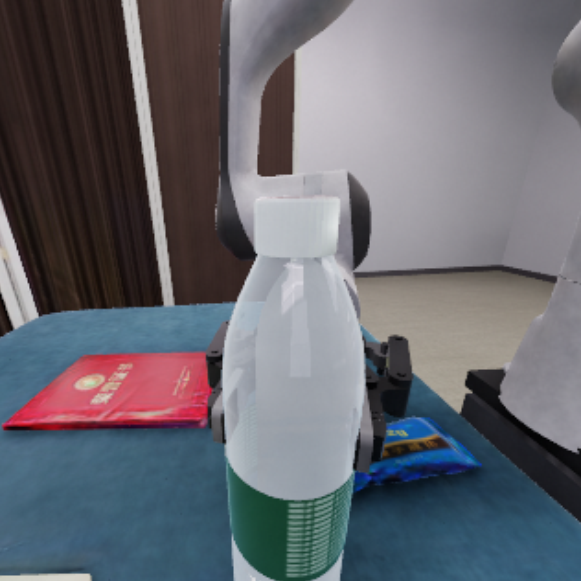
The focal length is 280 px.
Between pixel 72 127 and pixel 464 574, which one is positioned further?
pixel 72 127

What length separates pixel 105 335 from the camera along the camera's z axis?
18.76 inches

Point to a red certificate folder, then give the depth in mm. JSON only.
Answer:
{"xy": [184, 392], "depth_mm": 322}

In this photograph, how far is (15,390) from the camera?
0.310m

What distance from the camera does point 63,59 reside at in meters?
0.625

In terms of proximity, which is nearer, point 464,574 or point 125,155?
point 464,574

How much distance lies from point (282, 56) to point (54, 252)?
26.28 inches

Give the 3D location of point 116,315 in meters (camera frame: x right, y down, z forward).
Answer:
(-0.408, 0.062, 0.574)

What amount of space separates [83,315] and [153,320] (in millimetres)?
177

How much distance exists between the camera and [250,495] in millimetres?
109

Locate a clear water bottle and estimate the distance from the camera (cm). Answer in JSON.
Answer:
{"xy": [282, 357], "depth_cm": 9.3}

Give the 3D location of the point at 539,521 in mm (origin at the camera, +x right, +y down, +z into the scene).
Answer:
(176, 175, 229)

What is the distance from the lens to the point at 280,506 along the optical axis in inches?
4.14

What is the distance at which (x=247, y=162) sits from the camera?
1.047 ft

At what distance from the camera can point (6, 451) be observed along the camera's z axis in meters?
0.226

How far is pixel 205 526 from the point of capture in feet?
0.621

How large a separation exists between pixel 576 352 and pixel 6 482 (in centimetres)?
51.2

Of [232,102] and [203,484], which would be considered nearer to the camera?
[203,484]

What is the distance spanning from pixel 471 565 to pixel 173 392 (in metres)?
0.300
